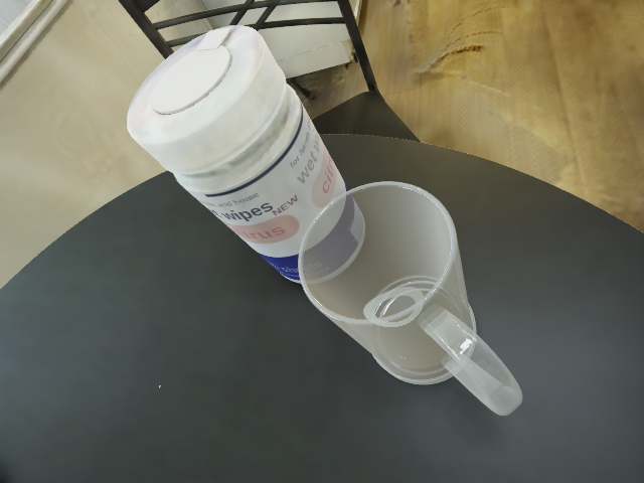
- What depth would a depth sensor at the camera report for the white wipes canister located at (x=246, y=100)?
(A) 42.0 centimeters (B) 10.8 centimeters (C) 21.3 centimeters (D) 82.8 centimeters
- (C)
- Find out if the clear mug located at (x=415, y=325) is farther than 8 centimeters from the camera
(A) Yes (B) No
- (A)
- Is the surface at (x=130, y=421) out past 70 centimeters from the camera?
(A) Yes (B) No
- (B)
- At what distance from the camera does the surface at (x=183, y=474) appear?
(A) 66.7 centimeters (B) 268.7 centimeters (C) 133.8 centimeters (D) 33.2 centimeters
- (D)
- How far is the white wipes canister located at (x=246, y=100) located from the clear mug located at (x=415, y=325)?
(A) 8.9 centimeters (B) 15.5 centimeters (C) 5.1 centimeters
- (B)
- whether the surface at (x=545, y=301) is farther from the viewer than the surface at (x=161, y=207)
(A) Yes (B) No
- (B)
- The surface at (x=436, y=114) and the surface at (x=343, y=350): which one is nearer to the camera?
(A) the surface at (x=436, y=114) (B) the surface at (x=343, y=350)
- (B)
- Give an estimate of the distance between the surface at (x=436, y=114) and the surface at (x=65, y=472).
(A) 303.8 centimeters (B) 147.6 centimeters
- (B)
